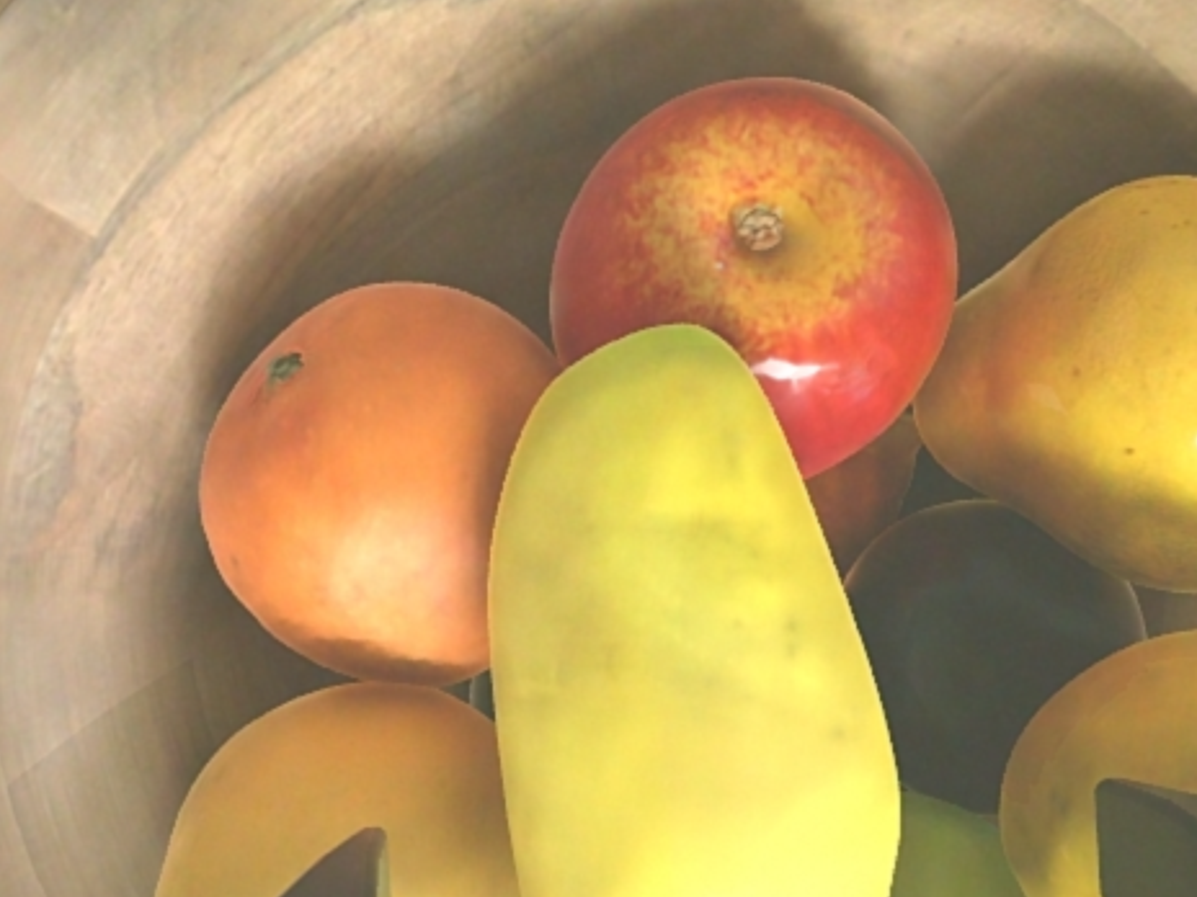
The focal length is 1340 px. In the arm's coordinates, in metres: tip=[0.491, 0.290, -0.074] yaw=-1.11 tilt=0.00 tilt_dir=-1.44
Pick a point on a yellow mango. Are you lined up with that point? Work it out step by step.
Yellow mango: at (710, 800)
Where the gripper would land: (713, 812)
Gap right in the picture ≈ 0.000 m
Gap up in the picture ≈ 0.001 m
Picture right, in the arm's axes = (cos(yaw), sin(yaw)) = (cos(-1.11), sin(-1.11)) = (0.445, -0.896)
Picture up, in the arm's axes = (-sin(yaw), cos(yaw)) = (0.896, 0.445)
Move = gap right × picture right + gap up × picture up = 0.000 × (0.445, -0.896) + 0.001 × (0.896, 0.445) = (0.001, 0.000) m
Goal = tip + move = (0.491, 0.290) + (0.001, 0.000) = (0.492, 0.290) m
Distance to move = √(0.001² + 0.000²) = 0.001 m
Lined up (within 0.02 m)? 0.001 < 0.02, so yes
